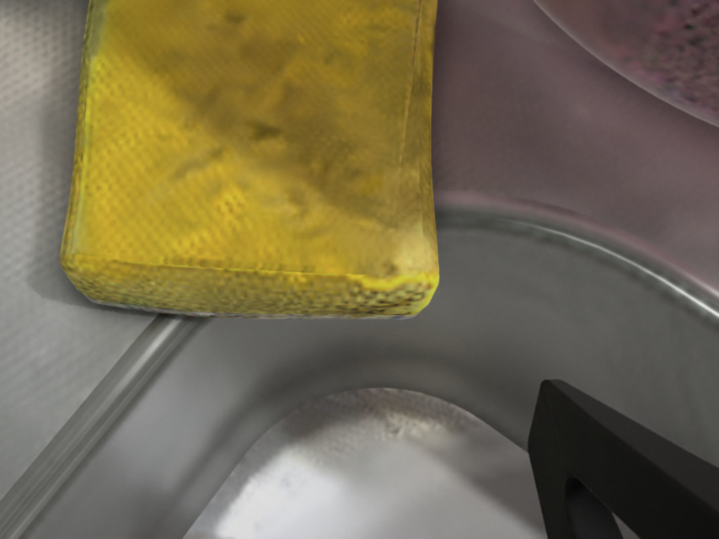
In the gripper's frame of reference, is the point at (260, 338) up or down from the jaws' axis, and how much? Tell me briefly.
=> Move the gripper 50 mm down.
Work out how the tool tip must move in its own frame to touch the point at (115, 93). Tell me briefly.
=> Shift 29 mm left, 28 mm up and 70 mm forward.
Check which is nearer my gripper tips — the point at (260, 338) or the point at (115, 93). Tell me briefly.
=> The point at (115, 93) is the nearer one.
